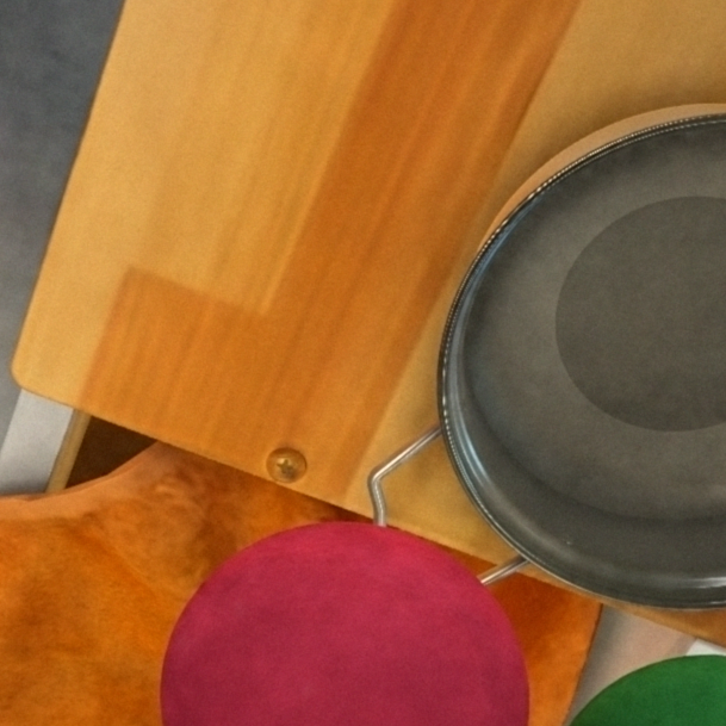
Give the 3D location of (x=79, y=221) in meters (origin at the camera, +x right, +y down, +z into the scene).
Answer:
(-0.056, -0.028, 0.257)

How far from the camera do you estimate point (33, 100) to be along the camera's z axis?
836 millimetres

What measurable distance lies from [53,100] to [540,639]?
1.974 feet

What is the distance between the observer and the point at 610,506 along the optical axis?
0.28 m

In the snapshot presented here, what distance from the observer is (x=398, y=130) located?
0.809ft

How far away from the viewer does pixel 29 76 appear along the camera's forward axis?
82.9cm

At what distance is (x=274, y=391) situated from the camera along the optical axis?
272 mm

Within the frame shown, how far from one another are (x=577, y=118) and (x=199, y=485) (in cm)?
12.5

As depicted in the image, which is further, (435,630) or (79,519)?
(79,519)

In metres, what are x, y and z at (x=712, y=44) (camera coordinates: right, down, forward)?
(0.064, -0.058, 0.237)

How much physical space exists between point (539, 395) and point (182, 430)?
2.99 inches

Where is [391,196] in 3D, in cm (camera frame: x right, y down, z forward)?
(0.6, -3.2, 25.2)

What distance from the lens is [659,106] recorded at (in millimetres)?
242

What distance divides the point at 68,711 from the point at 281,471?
0.12 metres

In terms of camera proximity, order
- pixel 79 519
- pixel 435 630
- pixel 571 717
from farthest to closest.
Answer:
pixel 571 717 → pixel 79 519 → pixel 435 630

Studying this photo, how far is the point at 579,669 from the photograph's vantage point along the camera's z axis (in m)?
0.34

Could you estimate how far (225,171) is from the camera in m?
0.25

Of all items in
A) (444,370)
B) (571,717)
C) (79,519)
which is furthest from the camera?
(571,717)

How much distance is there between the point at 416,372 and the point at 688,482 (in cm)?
6.3

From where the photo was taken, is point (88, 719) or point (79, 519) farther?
point (88, 719)

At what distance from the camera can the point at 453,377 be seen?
24.0 cm

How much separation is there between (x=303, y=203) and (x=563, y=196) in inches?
1.98

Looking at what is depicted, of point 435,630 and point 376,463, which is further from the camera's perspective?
point 376,463
